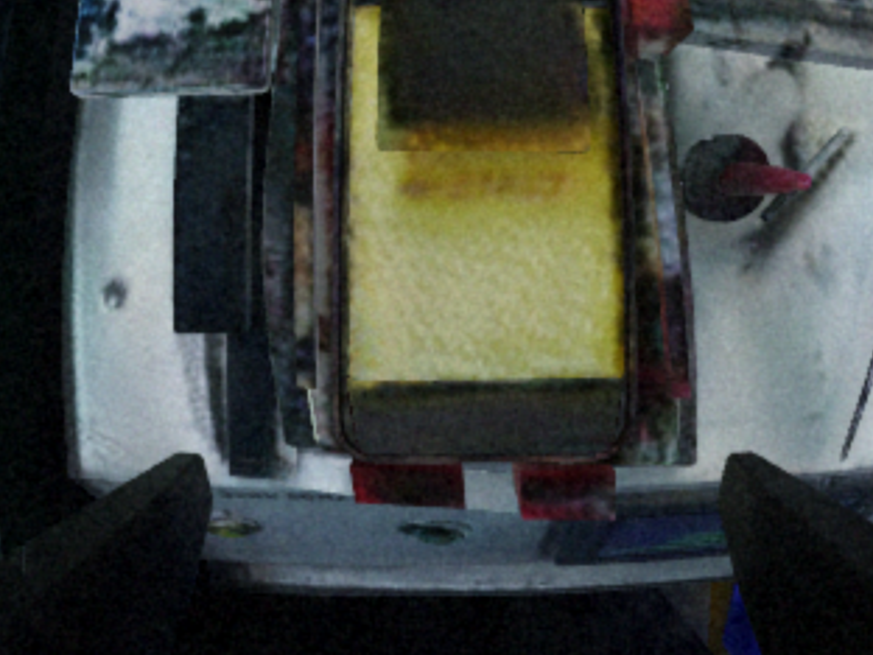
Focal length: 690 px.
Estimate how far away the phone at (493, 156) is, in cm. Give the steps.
Actual size ≈ 6.9 cm
Edge pixels: (332, 156), (628, 156)
Apparent size = 628 − 332 = 296 px
Distance from the camera = focal length × actual size ÷ apparent size = 690 × 6.9 ÷ 296 = 16.1 cm
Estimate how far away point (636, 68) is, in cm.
16.1
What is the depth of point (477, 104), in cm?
15.2
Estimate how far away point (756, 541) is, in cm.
8.9
